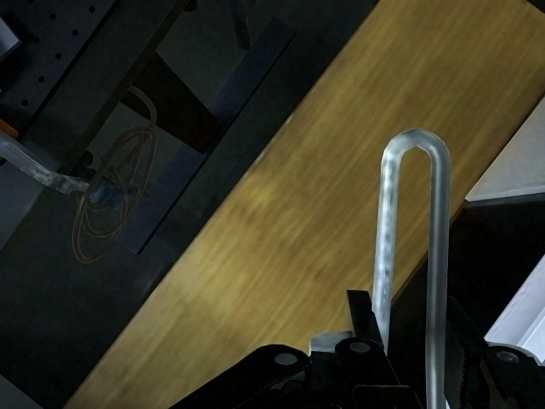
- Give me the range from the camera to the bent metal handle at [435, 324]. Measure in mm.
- About 143 mm.
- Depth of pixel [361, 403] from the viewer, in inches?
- About 3.6 in.
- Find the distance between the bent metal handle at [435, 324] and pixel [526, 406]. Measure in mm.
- About 52 mm.
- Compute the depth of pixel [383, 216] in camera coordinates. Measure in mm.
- About 143 mm.
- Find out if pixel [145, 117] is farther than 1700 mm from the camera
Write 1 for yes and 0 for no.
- 0
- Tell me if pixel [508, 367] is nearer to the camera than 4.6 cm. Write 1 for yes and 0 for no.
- 0
